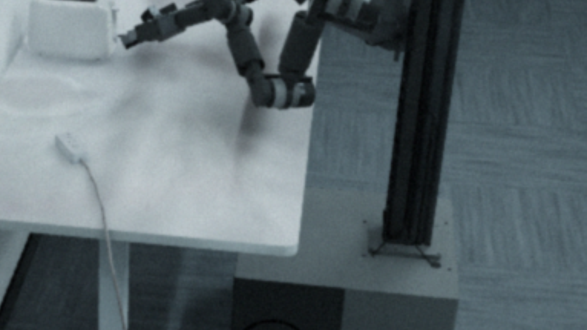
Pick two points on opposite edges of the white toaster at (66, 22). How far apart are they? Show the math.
Physical size ~ 23.9 cm
Opposite edges: (27, 19), (116, 27)
Size in the image = sqrt((116 - 27)**2 + (27 - 19)**2) = 89 px
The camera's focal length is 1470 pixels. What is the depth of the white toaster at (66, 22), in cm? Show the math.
Depth = focal length * physical size / size in the image = 1470 * 23.9 / 89 = 394.8 cm
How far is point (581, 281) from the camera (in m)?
4.412
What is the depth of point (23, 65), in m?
3.942
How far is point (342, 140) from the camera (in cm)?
524.6
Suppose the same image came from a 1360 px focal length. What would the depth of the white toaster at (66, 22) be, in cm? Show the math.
Depth = focal length * physical size / size in the image = 1360 * 23.9 / 89 = 365.2 cm
